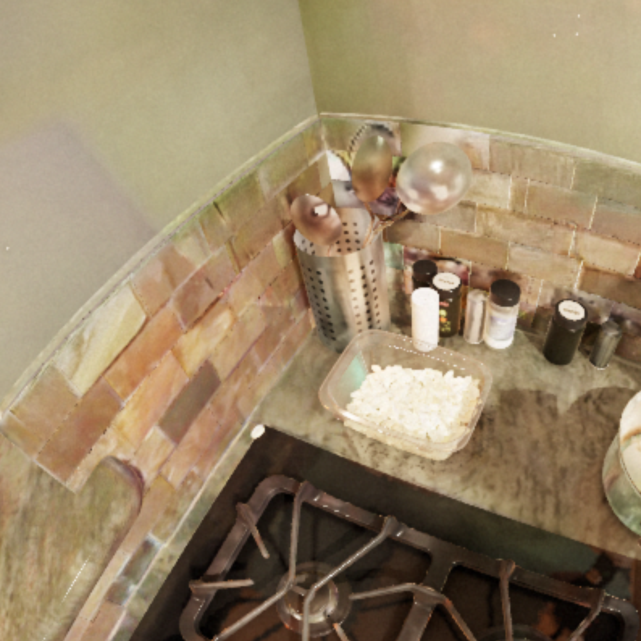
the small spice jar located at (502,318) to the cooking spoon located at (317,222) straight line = 27.6 cm
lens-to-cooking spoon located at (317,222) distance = 50.3 cm
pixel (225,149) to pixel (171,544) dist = 46.4 cm
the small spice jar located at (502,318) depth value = 56.8 cm
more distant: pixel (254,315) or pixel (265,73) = Pixel (254,315)
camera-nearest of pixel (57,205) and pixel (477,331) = Pixel (57,205)
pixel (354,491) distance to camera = 49.8 cm
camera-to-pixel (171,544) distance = 48.9 cm
